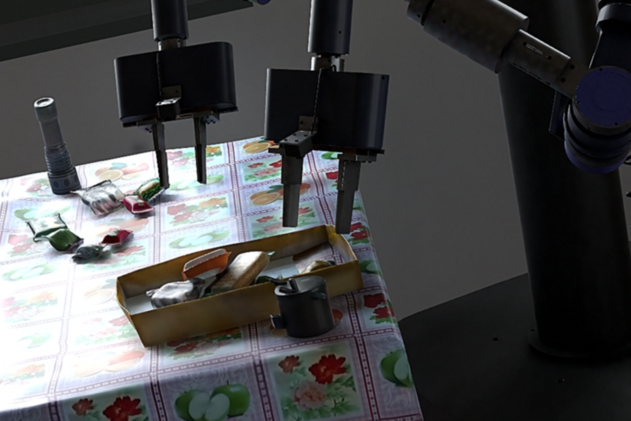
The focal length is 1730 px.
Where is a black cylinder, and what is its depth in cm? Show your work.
Location: (300, 321)
Edge pixels: (299, 277), (304, 338)
Apparent size = √((304 - 299)² + (338 - 277)²) = 61 px
Real size ≈ 7.8 cm
Depth = focal length · real size / apparent size = 1730 · 7.8 / 61 = 221.2 cm
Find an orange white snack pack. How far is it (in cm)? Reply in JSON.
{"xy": [216, 257], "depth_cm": 222.1}
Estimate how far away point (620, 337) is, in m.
2.649
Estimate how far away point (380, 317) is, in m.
2.094
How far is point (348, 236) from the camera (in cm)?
235.1
